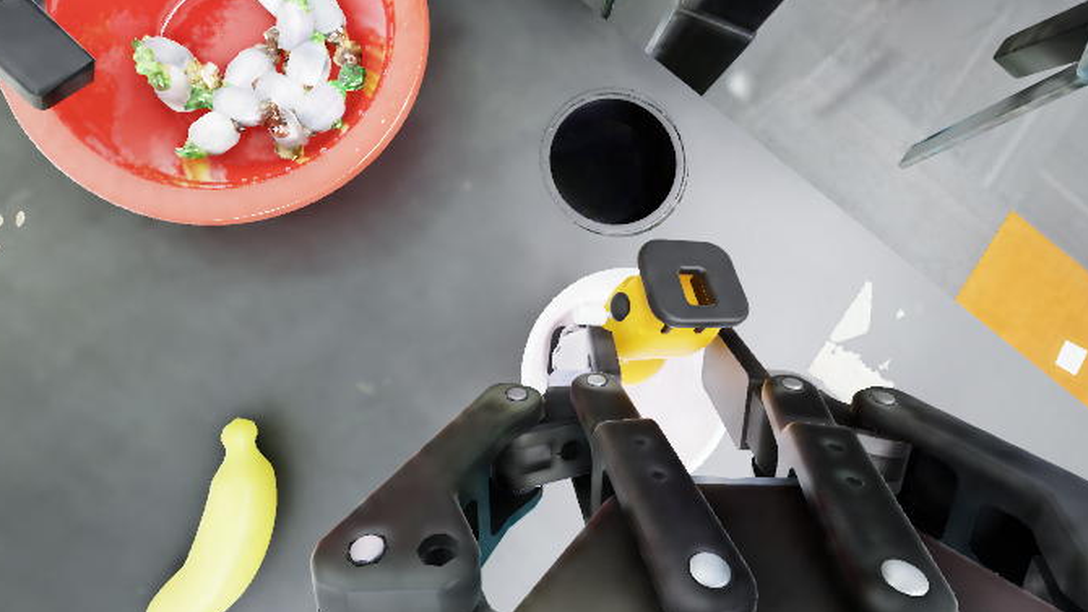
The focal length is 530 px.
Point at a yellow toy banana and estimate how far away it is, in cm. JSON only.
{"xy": [249, 504], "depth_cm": 23.4}
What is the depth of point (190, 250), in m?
0.27
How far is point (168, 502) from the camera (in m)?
0.25
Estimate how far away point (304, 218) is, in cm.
27.3
